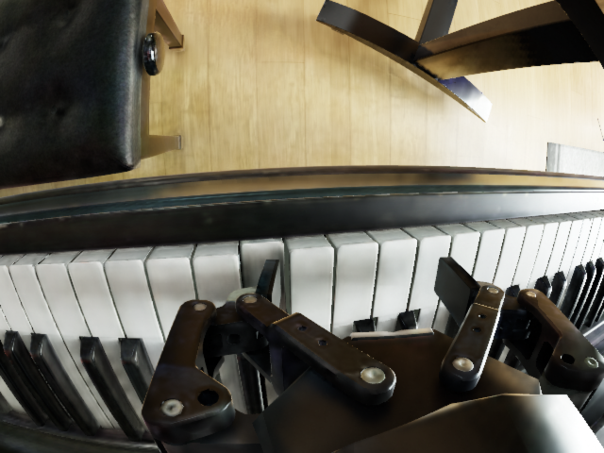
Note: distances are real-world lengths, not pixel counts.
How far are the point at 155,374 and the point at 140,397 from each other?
114 millimetres

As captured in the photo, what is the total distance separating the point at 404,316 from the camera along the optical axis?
0.560 ft

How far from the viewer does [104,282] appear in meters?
0.131

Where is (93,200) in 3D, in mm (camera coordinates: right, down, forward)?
(-123, -15, 151)

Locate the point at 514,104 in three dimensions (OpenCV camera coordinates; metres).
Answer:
(0.871, -0.500, 0.963)

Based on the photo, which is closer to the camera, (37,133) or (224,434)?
(224,434)

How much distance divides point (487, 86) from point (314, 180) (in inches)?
44.53

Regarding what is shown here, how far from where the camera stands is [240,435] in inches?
2.43

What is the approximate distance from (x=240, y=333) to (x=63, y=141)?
0.401 metres

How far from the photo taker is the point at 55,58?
277 millimetres

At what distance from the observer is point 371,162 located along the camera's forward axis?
3.036ft

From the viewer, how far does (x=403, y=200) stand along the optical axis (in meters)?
0.167

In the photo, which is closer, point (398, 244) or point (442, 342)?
point (442, 342)

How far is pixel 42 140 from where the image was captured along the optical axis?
309 mm

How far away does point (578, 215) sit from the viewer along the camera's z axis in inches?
7.97

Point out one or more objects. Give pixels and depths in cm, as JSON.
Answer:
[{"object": "piano", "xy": [293, 195], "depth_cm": 15.8}]

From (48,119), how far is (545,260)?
59.7 cm

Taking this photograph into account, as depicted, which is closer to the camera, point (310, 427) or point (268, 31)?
point (310, 427)
